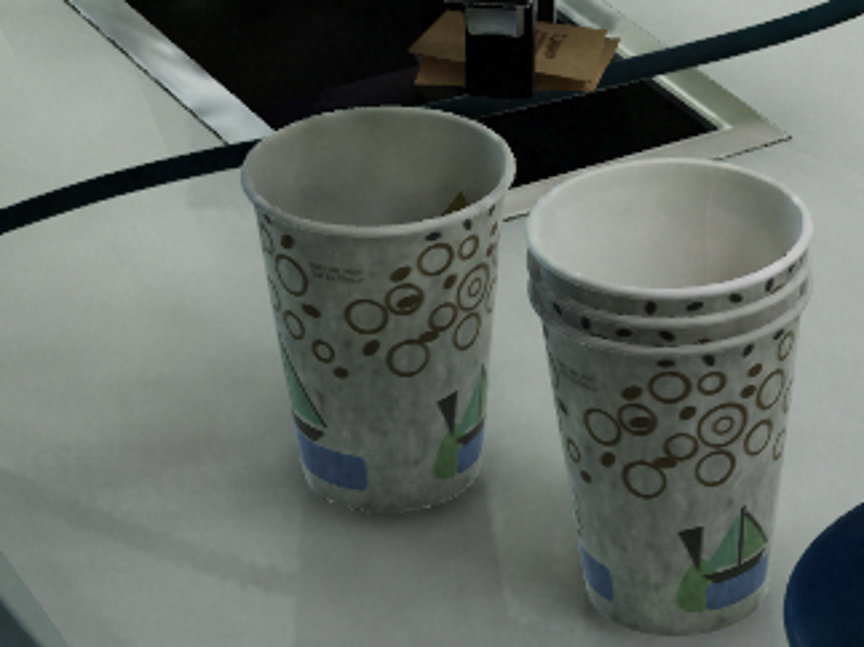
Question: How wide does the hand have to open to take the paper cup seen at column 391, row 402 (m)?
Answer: 0.07 m.

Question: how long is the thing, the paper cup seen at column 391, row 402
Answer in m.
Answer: 0.13 m.

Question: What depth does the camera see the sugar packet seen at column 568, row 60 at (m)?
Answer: 1.37 m.

